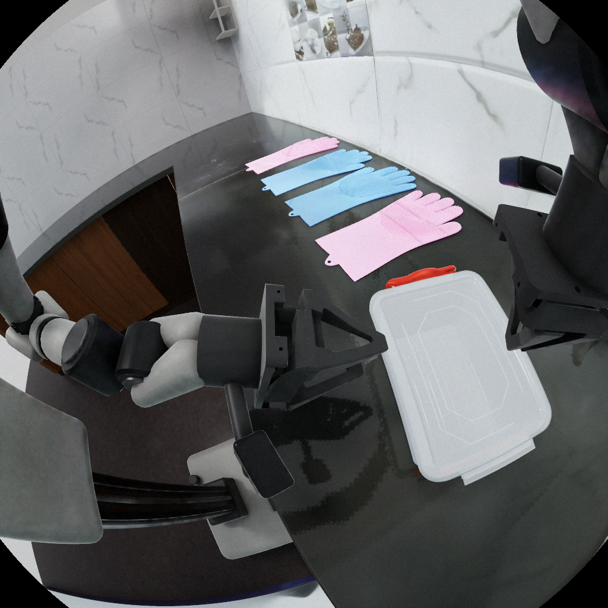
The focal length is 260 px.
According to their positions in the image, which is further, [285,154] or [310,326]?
[285,154]

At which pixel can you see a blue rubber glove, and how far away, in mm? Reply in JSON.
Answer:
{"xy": [336, 195], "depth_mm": 566}

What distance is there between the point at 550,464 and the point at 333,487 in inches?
11.11

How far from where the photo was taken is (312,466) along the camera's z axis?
0.26 m

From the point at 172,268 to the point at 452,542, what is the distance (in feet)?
5.46

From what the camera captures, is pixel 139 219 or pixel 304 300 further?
pixel 139 219

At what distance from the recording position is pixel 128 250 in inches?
48.23

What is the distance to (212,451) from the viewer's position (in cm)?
89.1

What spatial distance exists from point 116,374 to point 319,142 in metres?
0.90

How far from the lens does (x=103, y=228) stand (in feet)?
3.49

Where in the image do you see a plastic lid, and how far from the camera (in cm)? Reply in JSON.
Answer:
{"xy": [436, 379], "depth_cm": 20.8}

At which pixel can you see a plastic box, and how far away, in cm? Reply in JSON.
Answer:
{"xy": [439, 271], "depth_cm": 26.9}

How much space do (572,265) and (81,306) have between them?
193.8 centimetres

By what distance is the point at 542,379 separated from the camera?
25.0 centimetres

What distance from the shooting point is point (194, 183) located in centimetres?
80.1

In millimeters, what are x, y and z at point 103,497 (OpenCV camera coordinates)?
(-338, 326, 267)

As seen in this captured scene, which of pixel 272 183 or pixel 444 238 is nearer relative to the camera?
pixel 444 238

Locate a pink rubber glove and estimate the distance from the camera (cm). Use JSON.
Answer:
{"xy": [331, 143], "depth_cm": 77.7}

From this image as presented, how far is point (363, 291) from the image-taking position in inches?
15.59

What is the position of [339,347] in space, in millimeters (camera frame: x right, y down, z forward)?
(48, 57, 348)

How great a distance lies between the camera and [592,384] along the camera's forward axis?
8.37 inches
